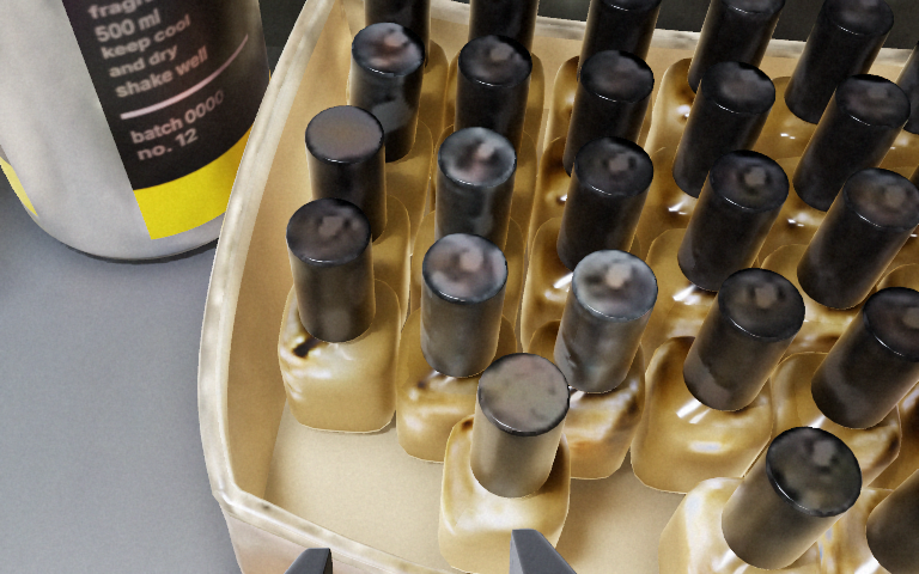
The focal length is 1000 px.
(1) You're looking through the wrist camera. How would you move to aim straight at the point at (165, 120)?
Solution: 5.5 centimeters left, 1.9 centimeters up
(2) Report the horizontal and vertical correction that brings the gripper in line with the point at (238, 67).
Solution: 4.0 centimeters left, 2.7 centimeters up
(3) Robot, how far up or down in your own frame do you need to shift to line up with the point at (211, 13)?
Solution: 4.2 centimeters up
(4) What's the remaining forward stroke to the point at (165, 120)?
Solution: 12.4 centimeters
(5) Exercise: find the lateral displacement from the fingertips to the point at (211, 13).
Solution: 4.2 centimeters left
